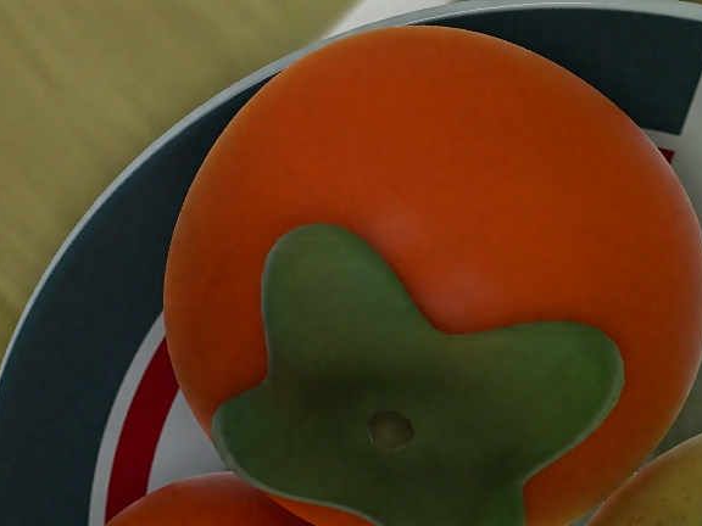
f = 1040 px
Comparing the spot at (578, 273) and the spot at (530, 3), the smaller distance from the camera belongs to the spot at (578, 273).
The camera depth at the orange persimmon located at (441, 272) is 112 mm.
The spot at (647, 5) appears at a camera distance of 145 mm.
The distance from the camera to the spot at (650, 60) minus the distance to the spot at (223, 228) comes out to 27 mm.
Looking through the camera, the spot at (611, 516) is about 134 mm away.
